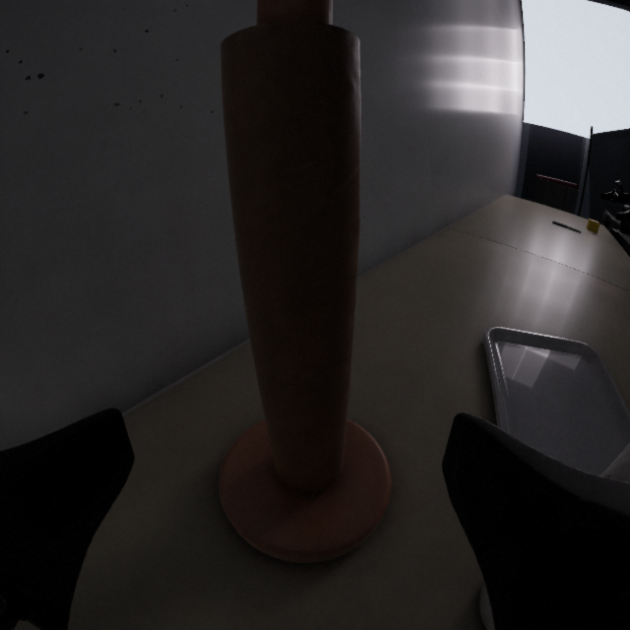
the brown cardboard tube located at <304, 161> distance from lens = 0.086 m
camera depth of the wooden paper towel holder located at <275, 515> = 0.176 m
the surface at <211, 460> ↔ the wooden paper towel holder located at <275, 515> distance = 0.085 m
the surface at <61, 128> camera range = 0.145 m
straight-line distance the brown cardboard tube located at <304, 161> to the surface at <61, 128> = 0.213 m
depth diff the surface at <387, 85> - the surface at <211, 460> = 0.172 m
